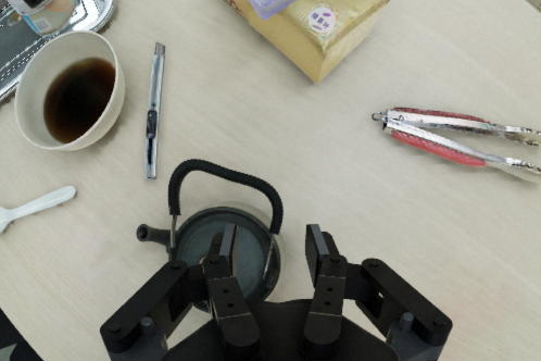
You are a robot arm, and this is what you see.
fingertip plane to the silver utility knife at <153, 94>: 0.146m.
nearest fingertip candidate the white bowl at <68, 88> vs the black teapot at <275, 239>: The black teapot.
gripper lateral delta to the silver utility knife at <153, 94>: Left 0.113m.
TCP correction for point <171, 188>: Left 0.065m and up 0.026m.
